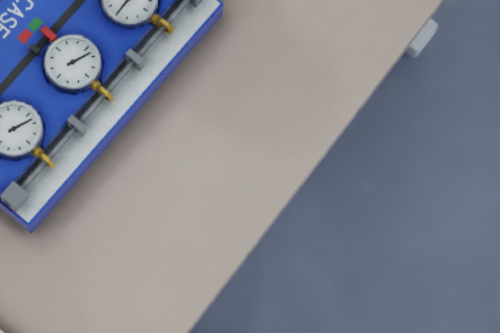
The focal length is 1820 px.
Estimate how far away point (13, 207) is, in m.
1.435
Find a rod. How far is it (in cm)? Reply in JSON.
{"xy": [67, 136], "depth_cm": 145.4}
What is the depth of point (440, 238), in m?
2.401
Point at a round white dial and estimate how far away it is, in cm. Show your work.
Pixel: (15, 130)
Edge pixels: (12, 160), (25, 102)
Size in the image = sqrt((25 - 12)^2 + (160 - 102)^2) = 59 px
Real size: about 4.8 cm
Distance = focal length * real size / size in the image = 1820 * 4.8 / 59 = 148.1 cm
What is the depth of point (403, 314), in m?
2.378
